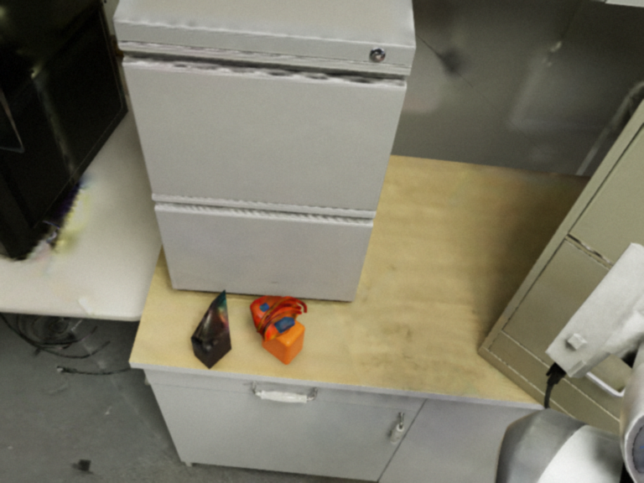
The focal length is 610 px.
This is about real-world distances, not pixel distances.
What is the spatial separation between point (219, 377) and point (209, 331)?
190 mm

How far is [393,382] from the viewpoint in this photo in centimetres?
123.2

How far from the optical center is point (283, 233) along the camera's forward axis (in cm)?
109.1

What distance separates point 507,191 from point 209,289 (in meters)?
0.80

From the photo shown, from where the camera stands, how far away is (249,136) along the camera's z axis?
0.90 meters

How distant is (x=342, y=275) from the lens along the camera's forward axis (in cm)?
119.8

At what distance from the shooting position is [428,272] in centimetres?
139.3

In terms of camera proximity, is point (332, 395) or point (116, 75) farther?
point (116, 75)

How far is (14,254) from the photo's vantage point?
5.023ft

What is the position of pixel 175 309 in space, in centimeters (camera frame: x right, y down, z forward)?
(-31.0, 14.5, 128.9)

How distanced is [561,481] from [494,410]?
36.11 inches

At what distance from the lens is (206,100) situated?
846mm

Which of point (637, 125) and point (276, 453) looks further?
point (276, 453)

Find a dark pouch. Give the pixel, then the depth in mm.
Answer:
(215, 325), 1157 mm

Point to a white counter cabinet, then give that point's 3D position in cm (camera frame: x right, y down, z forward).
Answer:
(262, 424), at (-14.8, 46.0, 152.9)

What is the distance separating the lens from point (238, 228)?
3.553 ft

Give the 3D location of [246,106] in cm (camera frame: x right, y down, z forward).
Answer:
(-10.5, -18.9, 85.2)

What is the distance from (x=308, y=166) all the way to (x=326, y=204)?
0.10 meters

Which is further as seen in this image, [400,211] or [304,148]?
[400,211]
